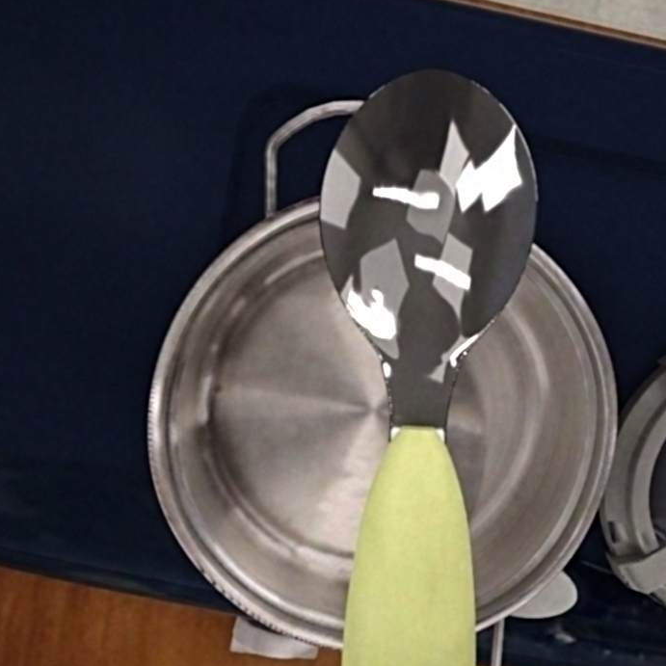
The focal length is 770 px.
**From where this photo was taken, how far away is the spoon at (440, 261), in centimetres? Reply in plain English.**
The estimated depth of the spoon at (440, 261) from the camera is 12.6 cm.

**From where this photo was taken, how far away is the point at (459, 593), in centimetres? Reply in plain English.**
The estimated depth of the point at (459, 593) from the camera is 11.8 cm.

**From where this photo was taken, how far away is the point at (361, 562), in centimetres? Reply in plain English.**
The estimated depth of the point at (361, 562) from the camera is 12.1 cm.

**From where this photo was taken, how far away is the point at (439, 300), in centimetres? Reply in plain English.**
The estimated depth of the point at (439, 300) from the camera is 12.6 cm.

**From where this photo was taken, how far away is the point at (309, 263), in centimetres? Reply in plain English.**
The estimated depth of the point at (309, 263) from the camera is 19.1 cm.

